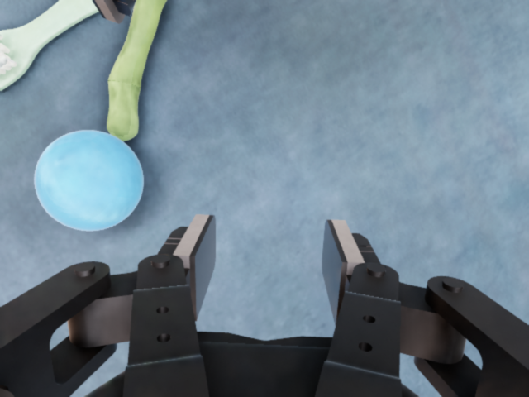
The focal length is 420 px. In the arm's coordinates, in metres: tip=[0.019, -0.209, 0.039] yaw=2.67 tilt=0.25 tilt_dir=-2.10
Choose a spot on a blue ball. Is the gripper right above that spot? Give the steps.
Blue ball: at (96, 169)
Spot straight below the gripper: (268, 209)
Offset right in the picture ≈ -0.097 m
Offset up in the picture ≈ 0.025 m
Picture right, in the arm's axes = (cos(yaw), sin(yaw)) = (cos(2.67), sin(2.67)) = (-0.891, 0.454)
Picture up, in the arm's axes = (-sin(yaw), cos(yaw)) = (-0.454, -0.891)
Move = offset right · picture right + offset up · picture up = -0.097 · (-0.891, 0.454) + 0.025 · (-0.454, -0.891) = (0.075, -0.066) m
Goal = tip + move = (0.019, -0.209) + (0.075, -0.066) = (0.094, -0.275) m
Length of the move = √(0.075² + (-0.066)²) = 0.100 m
Lined up (within 0.02 m)? 0.100 ≥ 0.02, so no
